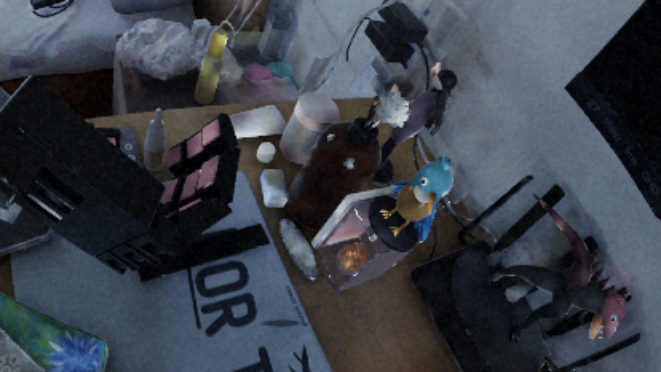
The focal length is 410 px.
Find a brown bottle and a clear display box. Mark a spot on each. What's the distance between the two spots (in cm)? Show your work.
Brown bottle: at (344, 171), depth ≈ 41.8 cm
Clear display box: at (369, 261), depth ≈ 41.0 cm
Gap across the image ≈ 9.4 cm
Depth gap = 41.8 - 41.0 = 0.8 cm
Straight-line distance = √(gap across the image² + depth gap²) = √(9.4² + 0.8²) = 9.4 cm
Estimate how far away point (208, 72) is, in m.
0.793
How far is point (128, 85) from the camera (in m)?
0.802
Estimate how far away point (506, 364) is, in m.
0.468
